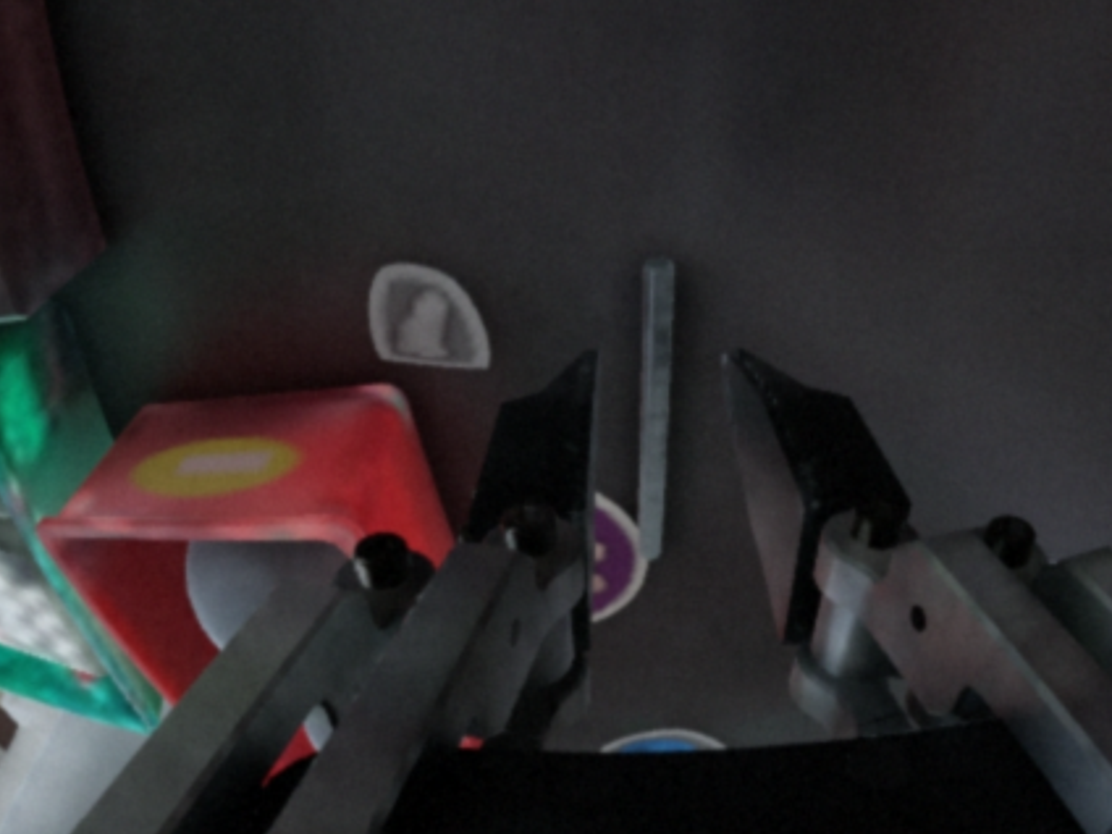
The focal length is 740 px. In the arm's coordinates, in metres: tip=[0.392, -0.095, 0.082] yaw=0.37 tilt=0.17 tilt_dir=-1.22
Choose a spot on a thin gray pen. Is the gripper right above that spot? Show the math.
Thin gray pen: at (659, 357)
Going straight down, the gripper lands at: (654, 289)
Error right in the image ~ 0.002 m
Error up in the image ~ -0.017 m
Image right, in the arm's axes = (cos(yaw), sin(yaw)) = (cos(0.37), sin(0.37)) = (0.932, 0.362)
Image up, in the arm's axes = (-sin(yaw), cos(yaw)) = (-0.362, 0.932)
Move = error right * image right + error up * image up = 0.002 * (0.932, 0.362) + (-0.017) * (-0.362, 0.932) = (0.008, -0.015) m
Target = tip + move = (0.392, -0.095) + (0.008, -0.015) = (0.400, -0.110) m
Distance to move = sqrt(0.008**2 + (-0.015)**2) = 0.017 m
Lined up (within 0.02 m)? 0.017 < 0.02, so yes
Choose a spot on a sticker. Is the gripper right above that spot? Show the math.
Sticker: at (426, 300)
Going straight down, the gripper lands at: (654, 289)
Error right in the image ~ -0.051 m
Error up in the image ~ -0.004 m
Image right, in the arm's axes = (cos(yaw), sin(yaw)) = (cos(0.37), sin(0.37)) = (0.932, 0.362)
Image up, in the arm's axes = (-sin(yaw), cos(yaw)) = (-0.362, 0.932)
Move = error right * image right + error up * image up = -0.051 * (0.932, 0.362) + (-0.004) * (-0.362, 0.932) = (-0.046, -0.022) m
Target = tip + move = (0.392, -0.095) + (-0.046, -0.022) = (0.346, -0.117) m
Distance to move = sqrt((-0.046)**2 + (-0.022)**2) = 0.051 m
Lined up (within 0.02 m)? 0.051 >= 0.02, so no
